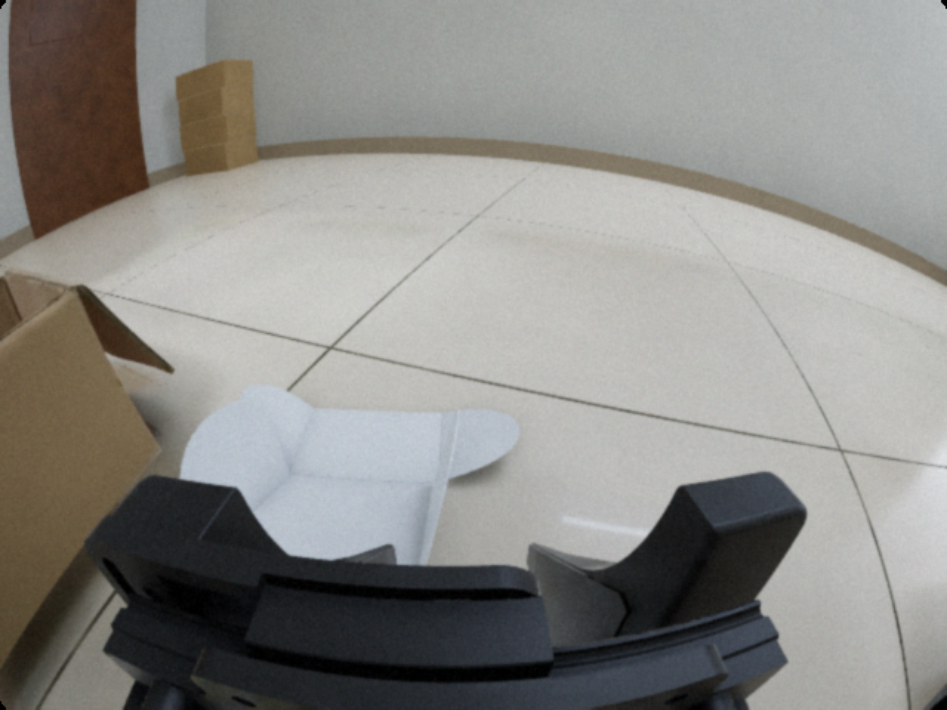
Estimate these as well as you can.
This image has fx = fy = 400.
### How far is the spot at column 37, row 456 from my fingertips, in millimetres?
About 282 mm

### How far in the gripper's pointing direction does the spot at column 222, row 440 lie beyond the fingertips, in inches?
About 3 in

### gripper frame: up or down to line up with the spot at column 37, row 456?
Up

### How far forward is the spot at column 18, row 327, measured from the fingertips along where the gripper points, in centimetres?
About 4 cm

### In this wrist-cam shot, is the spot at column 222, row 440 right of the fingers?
No

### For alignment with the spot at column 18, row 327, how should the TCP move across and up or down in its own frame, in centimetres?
Left by 30 cm, up by 9 cm

